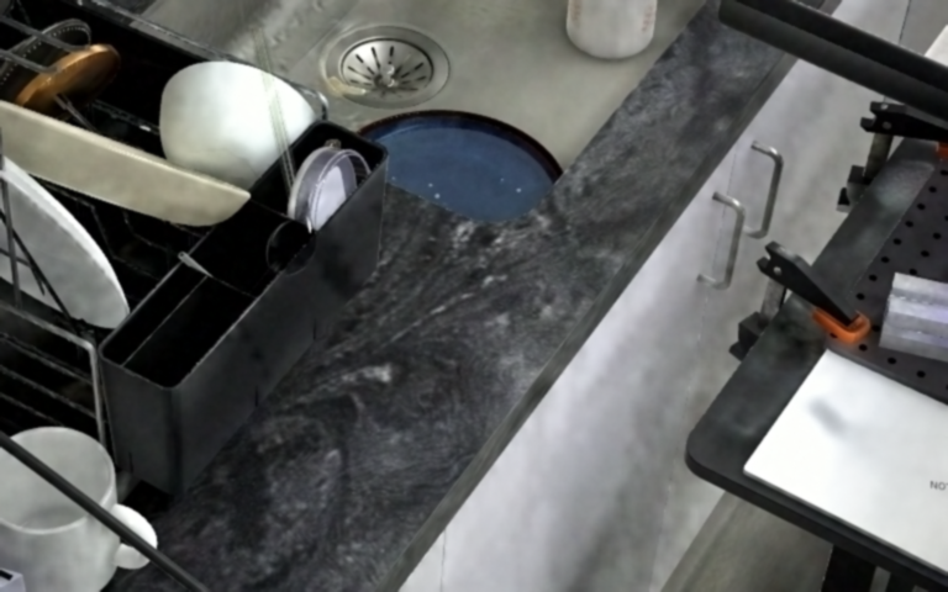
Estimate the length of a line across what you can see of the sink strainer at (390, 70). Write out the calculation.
True span ≈ 8.3 cm
Edge pixels: (342, 70), (431, 70)
Span in the image = 431 − 342 = 89 px
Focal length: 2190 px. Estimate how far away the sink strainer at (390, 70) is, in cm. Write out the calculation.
Depth = focal length × true span / span in the image = 2190 × 8.3 / 89 = 204.2 cm
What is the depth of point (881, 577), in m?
2.159
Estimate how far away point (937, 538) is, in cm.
164.4
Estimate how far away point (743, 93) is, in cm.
179.7
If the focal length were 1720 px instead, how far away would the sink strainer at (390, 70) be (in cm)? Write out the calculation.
Depth = focal length × true span / span in the image = 1720 × 8.3 / 89 = 160.4 cm
